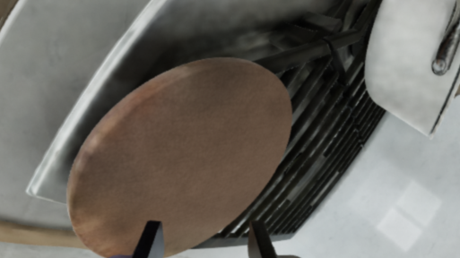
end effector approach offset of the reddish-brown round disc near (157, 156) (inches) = 1.0
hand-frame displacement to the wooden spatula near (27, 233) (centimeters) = left 15.5, down 5.6 and forward 4.4
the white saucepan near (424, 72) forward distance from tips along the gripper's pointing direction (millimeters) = 88
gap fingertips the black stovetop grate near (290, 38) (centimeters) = 17.2
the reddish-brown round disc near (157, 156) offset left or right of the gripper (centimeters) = left 2.8
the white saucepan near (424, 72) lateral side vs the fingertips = right
